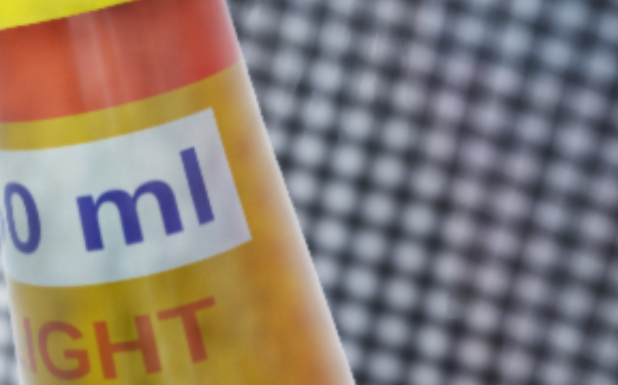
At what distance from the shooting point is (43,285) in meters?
0.102

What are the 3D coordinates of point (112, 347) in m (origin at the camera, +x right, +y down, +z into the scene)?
(-0.013, 0.010, 0.101)

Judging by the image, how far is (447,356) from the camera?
16.7 cm

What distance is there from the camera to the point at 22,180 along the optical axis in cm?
10.1

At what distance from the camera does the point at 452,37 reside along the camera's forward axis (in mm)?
159

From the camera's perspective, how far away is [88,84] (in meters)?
0.097

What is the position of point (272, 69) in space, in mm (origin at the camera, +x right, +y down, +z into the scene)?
(-4, -13, 162)

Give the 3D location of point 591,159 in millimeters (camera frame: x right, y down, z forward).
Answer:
(29, -3, 160)

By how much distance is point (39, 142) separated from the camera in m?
0.099

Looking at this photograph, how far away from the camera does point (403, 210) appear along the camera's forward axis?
0.164m

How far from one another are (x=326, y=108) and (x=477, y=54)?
17mm

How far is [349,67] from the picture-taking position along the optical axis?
6.34 inches

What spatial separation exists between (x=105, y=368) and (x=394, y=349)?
7.1 cm

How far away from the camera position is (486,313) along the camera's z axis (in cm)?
16.6

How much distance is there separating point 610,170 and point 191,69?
7.2 centimetres
